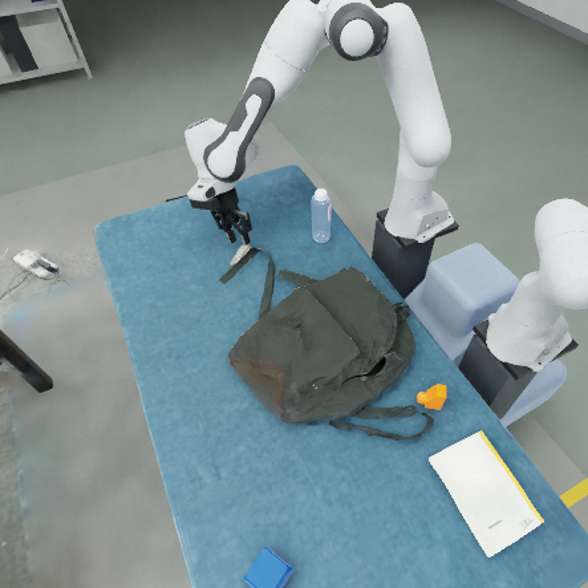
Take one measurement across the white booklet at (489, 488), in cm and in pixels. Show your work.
Physical size ~ 13.9 cm
Edge pixels: (458, 508), (512, 474)
Size in the image = sqrt((512 - 458)**2 + (508 - 474)**2) = 64 px
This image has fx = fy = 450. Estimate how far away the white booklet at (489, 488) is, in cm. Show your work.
Distance = focal length * physical size / size in the image = 450 * 13.9 / 64 = 97.7 cm
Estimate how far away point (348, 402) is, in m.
1.02
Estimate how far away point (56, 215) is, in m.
2.58
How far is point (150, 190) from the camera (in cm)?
274.1
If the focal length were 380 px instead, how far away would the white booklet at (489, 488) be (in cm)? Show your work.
Distance = focal length * physical size / size in the image = 380 * 13.9 / 64 = 82.5 cm
